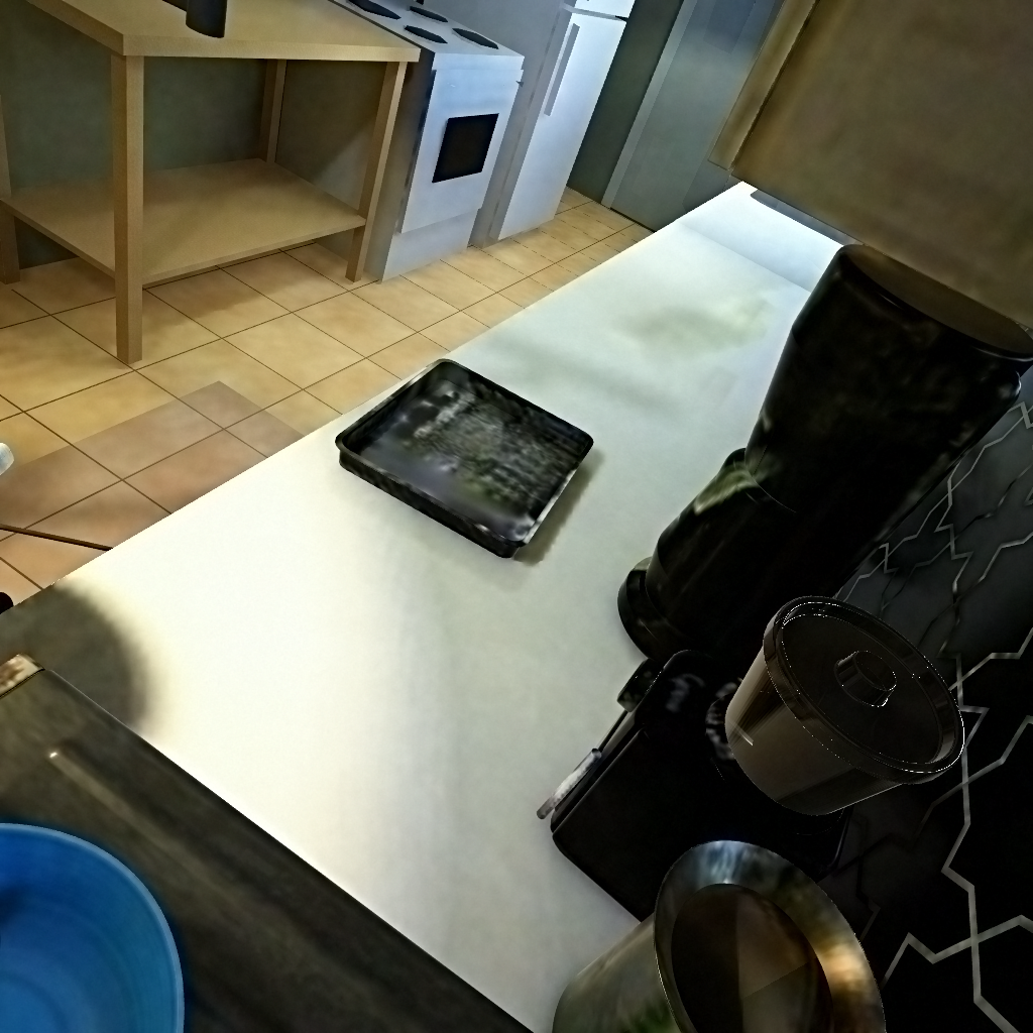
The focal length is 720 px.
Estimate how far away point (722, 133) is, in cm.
50.9
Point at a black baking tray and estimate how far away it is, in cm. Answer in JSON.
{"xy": [463, 478], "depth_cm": 87.2}
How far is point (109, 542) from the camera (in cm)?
175.5
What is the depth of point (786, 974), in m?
0.424
